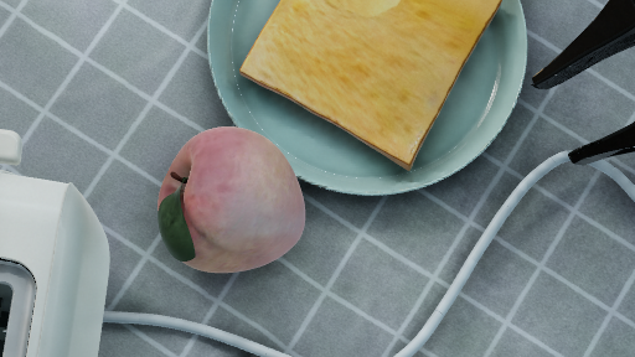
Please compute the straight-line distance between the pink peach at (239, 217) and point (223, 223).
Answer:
9 mm
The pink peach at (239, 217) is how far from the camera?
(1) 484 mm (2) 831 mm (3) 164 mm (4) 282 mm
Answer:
2
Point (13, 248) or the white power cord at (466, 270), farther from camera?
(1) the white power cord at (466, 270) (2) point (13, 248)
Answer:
1
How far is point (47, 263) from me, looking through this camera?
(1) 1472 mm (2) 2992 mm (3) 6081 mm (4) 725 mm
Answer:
4
